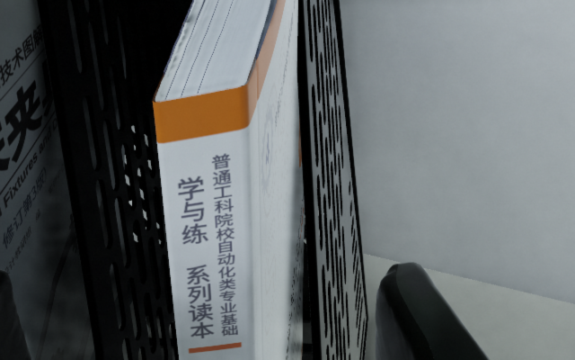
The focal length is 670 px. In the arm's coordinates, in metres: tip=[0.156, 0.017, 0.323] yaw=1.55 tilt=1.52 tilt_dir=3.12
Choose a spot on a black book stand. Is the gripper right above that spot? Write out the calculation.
Black book stand: pixel (150, 297)
Spot straight below the gripper: below the image
Offset right in the image: about -0.065 m
Offset up in the image: about 0.143 m
Image right, in the arm's axes = (cos(yaw), sin(yaw)) = (cos(1.55), sin(1.55)) = (0.021, 1.000)
Image up, in the arm's axes = (-sin(yaw), cos(yaw)) = (-1.000, 0.021)
Move = offset right * image right + offset up * image up = -0.065 * (0.021, 1.000) + 0.143 * (-1.000, 0.021) = (-0.144, -0.062) m
Target = tip + move = (0.156, 0.017) + (-0.144, -0.062) = (0.012, -0.045) m
Length of the move = sqrt((-0.144)^2 + (-0.062)^2) = 0.157 m
Lined up (within 0.02 m)? 0.157 >= 0.02, so no
